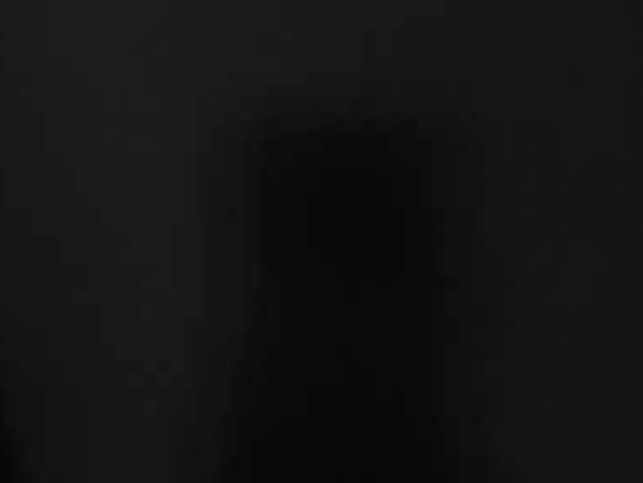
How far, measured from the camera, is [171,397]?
105 mm

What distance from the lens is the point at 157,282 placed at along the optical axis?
105 millimetres

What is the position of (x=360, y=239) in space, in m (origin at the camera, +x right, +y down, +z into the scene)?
(0.003, 0.000, 0.105)

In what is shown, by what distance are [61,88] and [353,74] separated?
22 millimetres

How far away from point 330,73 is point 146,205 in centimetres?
1.7

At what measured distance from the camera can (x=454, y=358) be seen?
0.105 metres

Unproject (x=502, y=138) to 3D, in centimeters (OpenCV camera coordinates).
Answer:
(1.3, -0.8, 10.6)

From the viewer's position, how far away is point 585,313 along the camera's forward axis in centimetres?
10.6

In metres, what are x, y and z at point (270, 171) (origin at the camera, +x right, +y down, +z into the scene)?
(-0.004, -0.005, 0.105)

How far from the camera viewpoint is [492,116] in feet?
0.348

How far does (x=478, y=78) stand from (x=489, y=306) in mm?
17

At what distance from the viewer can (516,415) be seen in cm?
10.5

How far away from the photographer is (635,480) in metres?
0.105

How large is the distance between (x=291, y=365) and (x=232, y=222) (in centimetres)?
1.1

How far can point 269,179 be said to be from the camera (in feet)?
0.346

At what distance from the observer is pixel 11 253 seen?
0.105m
